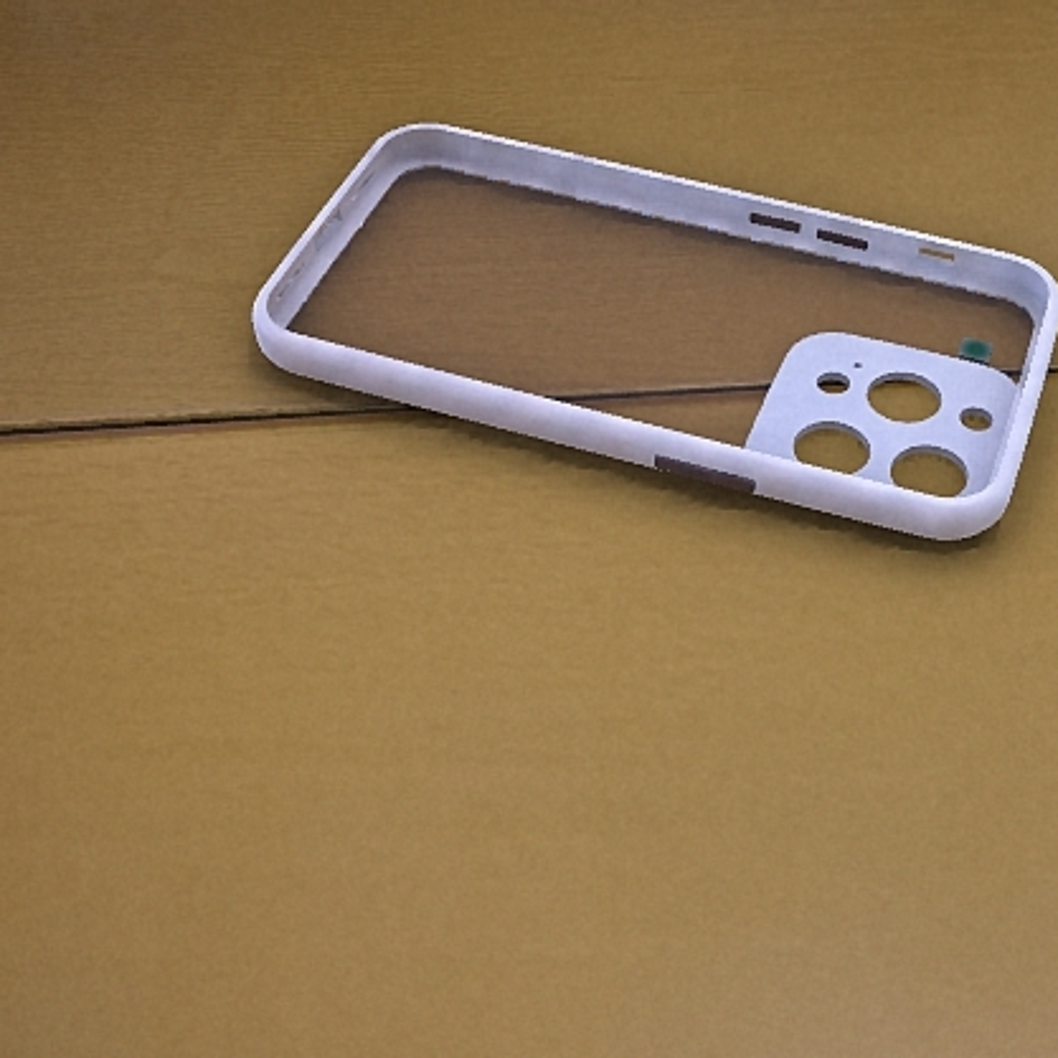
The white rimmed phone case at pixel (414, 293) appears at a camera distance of 32.6 centimetres.
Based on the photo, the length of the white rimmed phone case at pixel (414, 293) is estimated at 15.4 centimetres.
